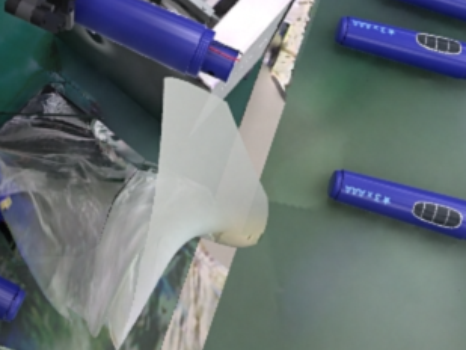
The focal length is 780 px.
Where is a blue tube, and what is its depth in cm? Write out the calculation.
Pixel: (193, 42)
Edge pixels: (145, 57), (167, 9)
Size in the image = sqrt((167 - 145)^2 + (57 - 9)^2) = 53 px
Physical size ≈ 3.9 cm
Distance from the camera = focal length * physical size / size in the image = 780 * 3.9 / 53 = 57.4 cm
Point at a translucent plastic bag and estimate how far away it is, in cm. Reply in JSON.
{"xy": [113, 281], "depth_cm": 63.7}
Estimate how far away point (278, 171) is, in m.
0.792
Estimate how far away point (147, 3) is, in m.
0.576
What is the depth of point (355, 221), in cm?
79.1
